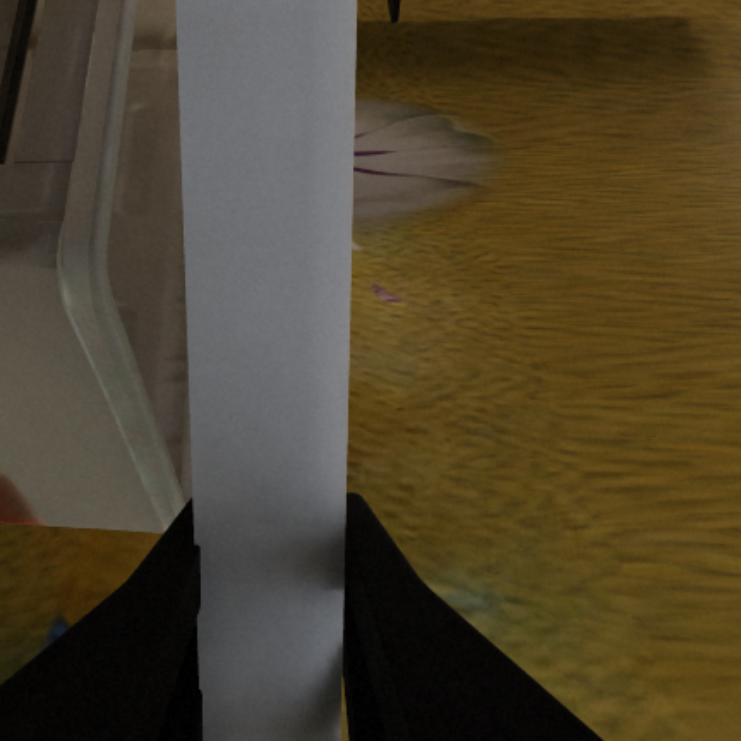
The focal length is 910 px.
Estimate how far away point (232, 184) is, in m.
0.110
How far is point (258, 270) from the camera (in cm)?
11.3
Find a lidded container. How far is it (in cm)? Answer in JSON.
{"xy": [258, 379], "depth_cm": 11.8}
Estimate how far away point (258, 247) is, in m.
0.112
